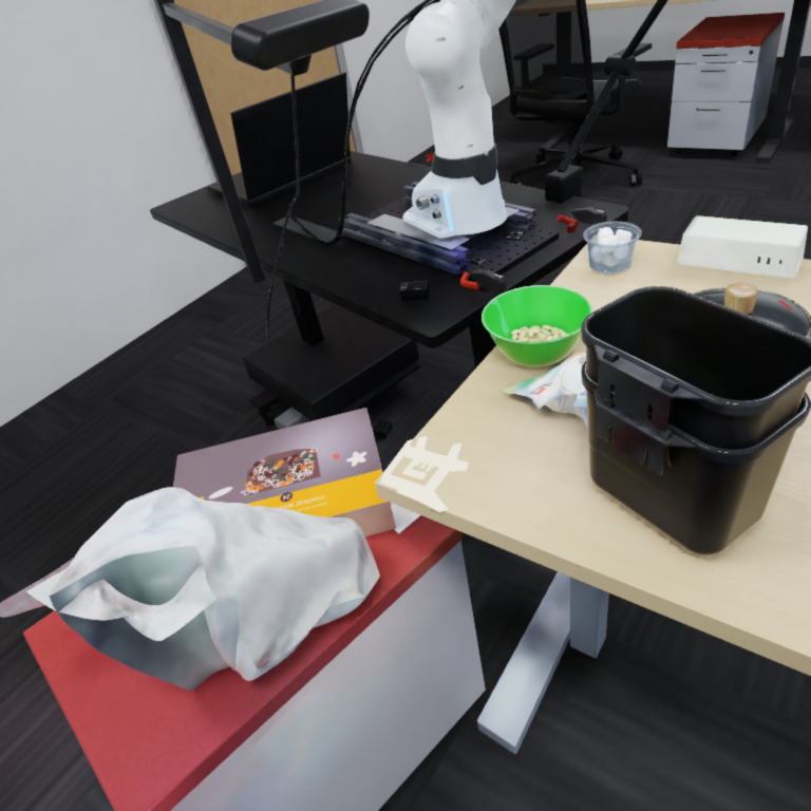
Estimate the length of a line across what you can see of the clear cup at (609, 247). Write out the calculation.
True size ≈ 7.7 cm
Endpoints: (588, 247), (635, 247)
Size in pixels = 635 − 588 = 47 px
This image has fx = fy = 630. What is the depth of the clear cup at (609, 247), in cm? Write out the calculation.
Depth = focal length × true size ÷ size in pixels = 630 × 7.7 ÷ 47 = 103.2 cm
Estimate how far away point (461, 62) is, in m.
1.015
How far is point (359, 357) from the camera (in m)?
2.085
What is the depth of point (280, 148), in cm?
168.7
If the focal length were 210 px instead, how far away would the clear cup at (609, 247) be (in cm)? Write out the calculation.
Depth = focal length × true size ÷ size in pixels = 210 × 7.7 ÷ 47 = 34.4 cm
